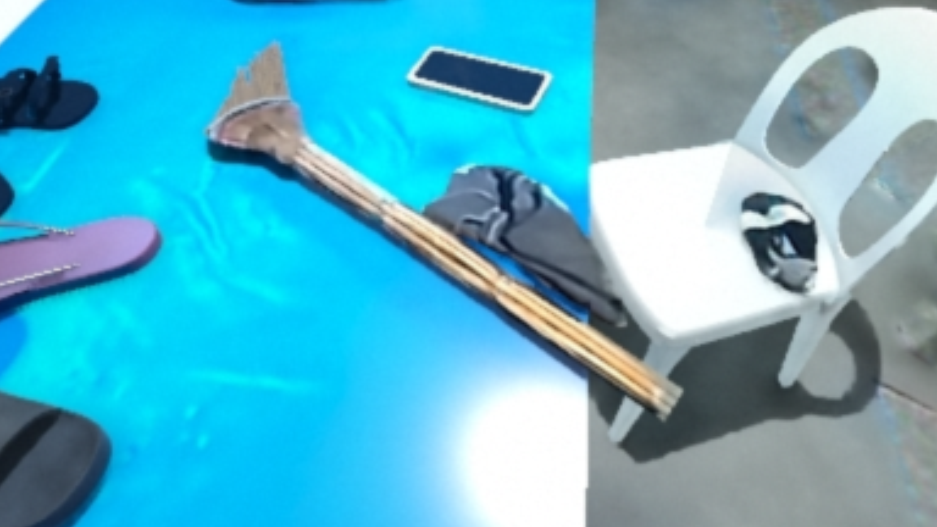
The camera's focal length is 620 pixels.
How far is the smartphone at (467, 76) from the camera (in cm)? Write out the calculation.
Physical span ≈ 17.5 cm
Endpoints: (417, 64), (544, 96)
Apparent span = √((544 − 417)² + (96 − 64)²) = 131 px
Distance from the camera = focal length × physical span ÷ apparent span = 620 × 17.5 ÷ 131 = 82.8 cm
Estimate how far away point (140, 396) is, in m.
0.544
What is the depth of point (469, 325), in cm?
59.7
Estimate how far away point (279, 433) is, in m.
0.527
